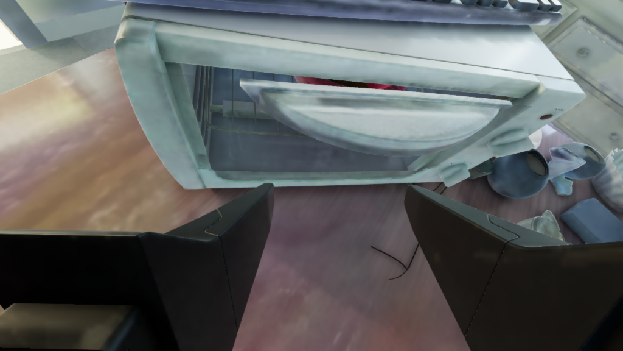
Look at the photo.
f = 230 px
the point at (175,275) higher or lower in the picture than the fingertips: lower
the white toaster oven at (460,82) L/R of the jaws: right
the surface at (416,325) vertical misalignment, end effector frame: down by 22.5cm
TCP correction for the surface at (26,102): left by 36.3cm; up by 1.8cm
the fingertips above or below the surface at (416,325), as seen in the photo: above
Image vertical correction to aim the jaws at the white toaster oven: up
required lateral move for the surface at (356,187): right
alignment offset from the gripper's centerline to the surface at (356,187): right by 5.1cm; down by 10.5cm
